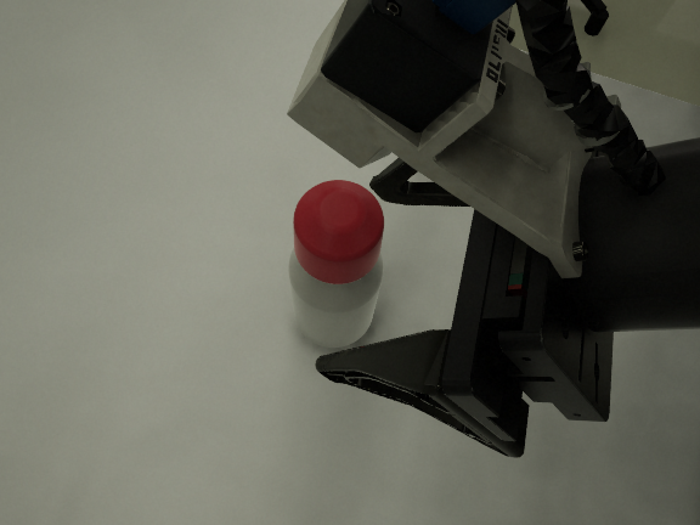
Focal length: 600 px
> please estimate depth for the point at (603, 327)
18.2 centimeters.
> Depth of the bottle near (344, 259) from the viewer?
30.9 centimeters.
> Which object has the greater depth, the point at (312, 109) or the point at (433, 267)?
The point at (433, 267).
> Distance of the point at (301, 360) from the lens?
44.6 centimeters.
> Next: the point at (323, 398) or the point at (231, 4), which is closer to the camera?
The point at (323, 398).
> The point at (669, 428) — depth?
43.6 centimeters.
